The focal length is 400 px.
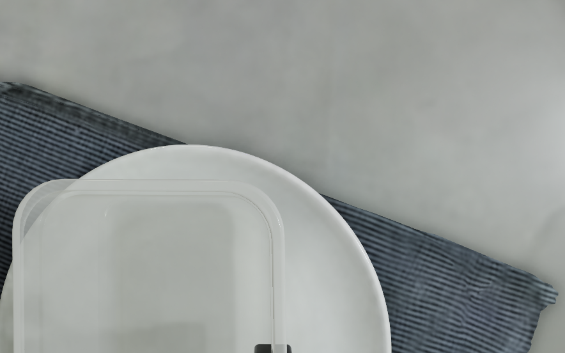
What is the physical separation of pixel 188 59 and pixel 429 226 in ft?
0.523

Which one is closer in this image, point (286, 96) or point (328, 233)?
point (328, 233)

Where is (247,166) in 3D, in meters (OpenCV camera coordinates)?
(-0.017, -0.005, 0.194)

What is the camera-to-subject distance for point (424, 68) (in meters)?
0.217

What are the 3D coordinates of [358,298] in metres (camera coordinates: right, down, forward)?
(0.037, 0.059, 0.195)

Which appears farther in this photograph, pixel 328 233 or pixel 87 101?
pixel 87 101

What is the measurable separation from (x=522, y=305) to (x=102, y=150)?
23.8cm

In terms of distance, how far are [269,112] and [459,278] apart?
0.133 metres

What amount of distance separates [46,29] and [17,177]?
0.086 m

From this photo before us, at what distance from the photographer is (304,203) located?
7.63 inches

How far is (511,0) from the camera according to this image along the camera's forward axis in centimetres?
21.5

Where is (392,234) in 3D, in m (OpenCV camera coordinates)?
(0.058, 0.030, 0.212)

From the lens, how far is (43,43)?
0.748ft

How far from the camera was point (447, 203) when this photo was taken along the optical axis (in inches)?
8.45

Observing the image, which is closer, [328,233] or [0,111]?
[328,233]

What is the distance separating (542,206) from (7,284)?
276mm

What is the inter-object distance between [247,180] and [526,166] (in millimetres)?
145

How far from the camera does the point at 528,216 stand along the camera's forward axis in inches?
8.36

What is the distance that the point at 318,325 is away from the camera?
0.205m

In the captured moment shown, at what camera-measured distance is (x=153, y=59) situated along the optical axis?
224 millimetres

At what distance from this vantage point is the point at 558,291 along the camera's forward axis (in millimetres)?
211
